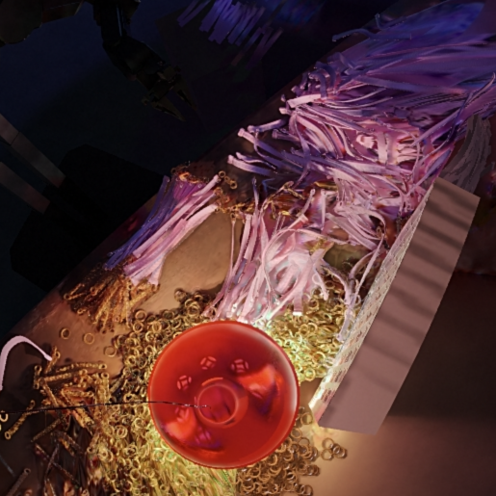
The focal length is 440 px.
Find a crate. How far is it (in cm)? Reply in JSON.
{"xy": [395, 304], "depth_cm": 52.8}
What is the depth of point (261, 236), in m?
1.003
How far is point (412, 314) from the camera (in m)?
0.521
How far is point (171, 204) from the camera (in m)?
1.093
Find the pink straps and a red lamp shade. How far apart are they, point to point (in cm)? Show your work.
Pink straps: at (296, 269), depth ≈ 99.2 cm
Red lamp shade: at (210, 376), depth ≈ 69.6 cm
Offset across the image ≈ 23.7 cm
Depth offset = 99.2 − 69.6 = 29.6 cm
Distance = √(offset across the image² + depth offset²) = √(23.7² + 29.6²) = 37.9 cm
